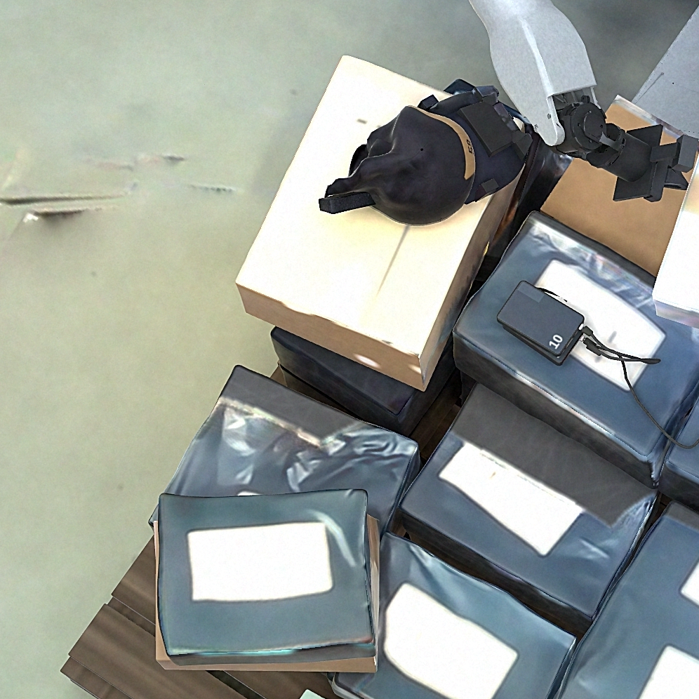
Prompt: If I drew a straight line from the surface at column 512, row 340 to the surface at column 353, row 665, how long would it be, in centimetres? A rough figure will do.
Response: 54

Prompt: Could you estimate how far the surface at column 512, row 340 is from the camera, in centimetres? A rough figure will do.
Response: 361

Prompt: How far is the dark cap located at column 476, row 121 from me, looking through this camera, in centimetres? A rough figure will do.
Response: 361

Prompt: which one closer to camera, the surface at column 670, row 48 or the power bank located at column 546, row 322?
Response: power bank located at column 546, row 322

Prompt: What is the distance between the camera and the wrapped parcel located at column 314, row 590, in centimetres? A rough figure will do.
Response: 353

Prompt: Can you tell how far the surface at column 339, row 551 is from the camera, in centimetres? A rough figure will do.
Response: 354

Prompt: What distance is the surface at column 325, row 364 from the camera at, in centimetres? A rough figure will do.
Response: 378

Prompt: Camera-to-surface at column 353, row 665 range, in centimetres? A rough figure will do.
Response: 361

